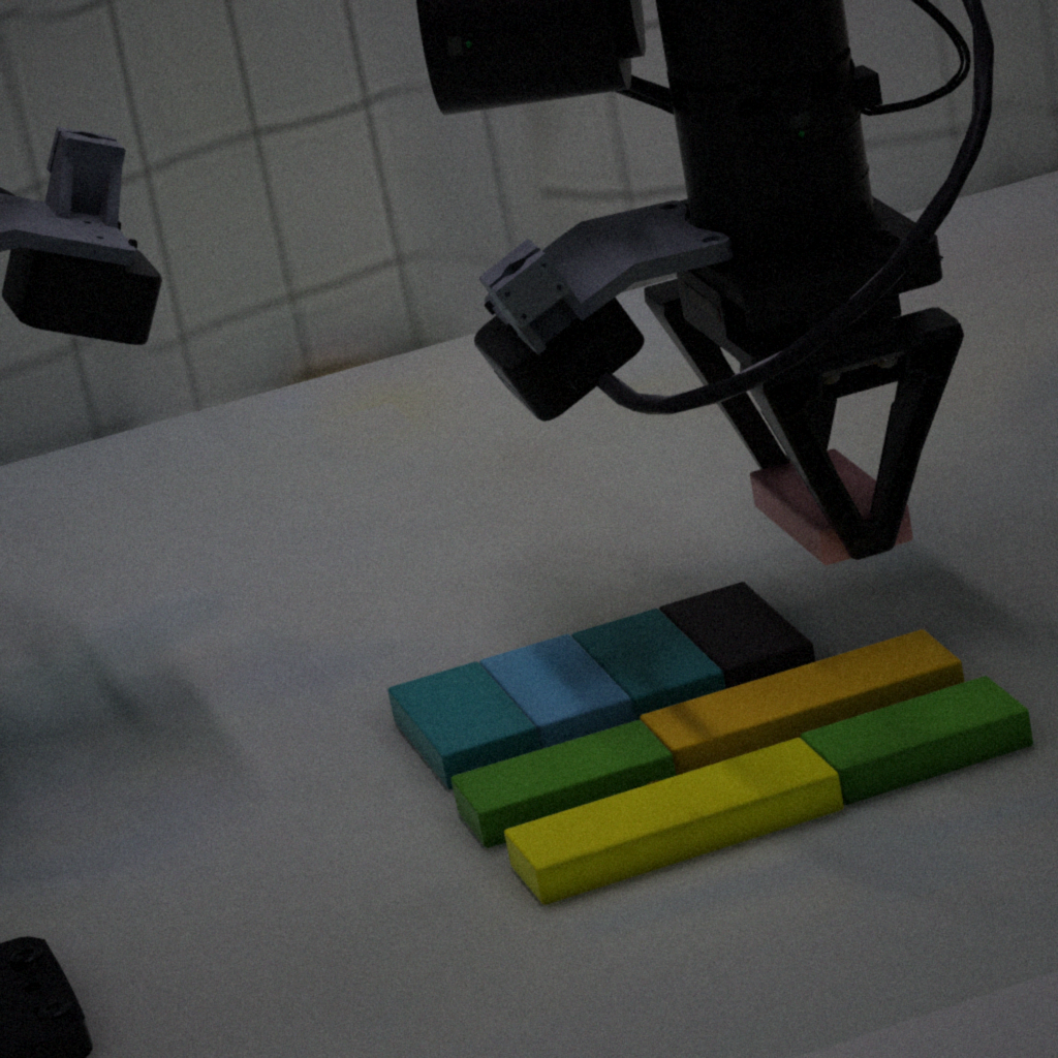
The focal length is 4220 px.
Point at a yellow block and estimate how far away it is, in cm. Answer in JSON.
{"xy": [803, 781], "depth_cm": 124.0}
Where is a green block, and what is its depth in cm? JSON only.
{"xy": [963, 710], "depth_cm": 126.5}
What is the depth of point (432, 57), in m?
1.280
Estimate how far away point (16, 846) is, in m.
1.330
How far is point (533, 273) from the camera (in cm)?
127.0
